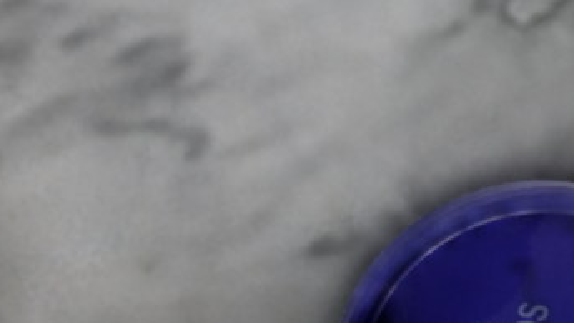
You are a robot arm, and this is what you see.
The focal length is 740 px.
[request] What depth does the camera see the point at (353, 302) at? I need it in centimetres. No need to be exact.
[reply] 16cm
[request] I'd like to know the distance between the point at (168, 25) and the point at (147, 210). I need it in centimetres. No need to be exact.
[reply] 4cm
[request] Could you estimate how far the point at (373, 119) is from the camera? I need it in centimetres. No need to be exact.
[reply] 16cm
